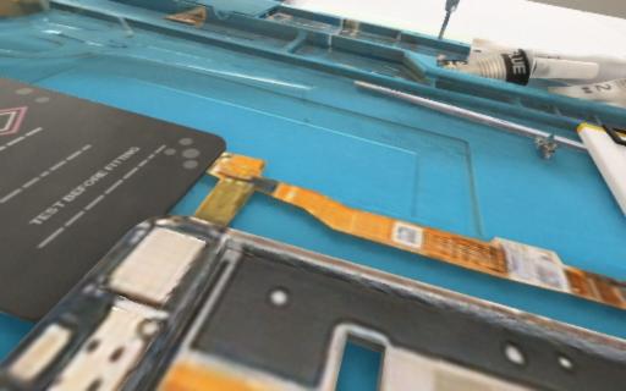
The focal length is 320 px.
Operator: Where along the depth axis is the spot at <341, 194>, counting from the camera?
Robot: 9.9 centimetres.
Operator: please estimate depth for the grey screwdriver at <449, 4>
Robot: 19.7 centimetres.
Operator: How far is the spot at <351, 304> away from the orange flex cable at <515, 259>?
Robot: 4.9 centimetres.
Operator: How far does the camera sit from the spot at <204, 5>?
Robot: 20.5 centimetres.
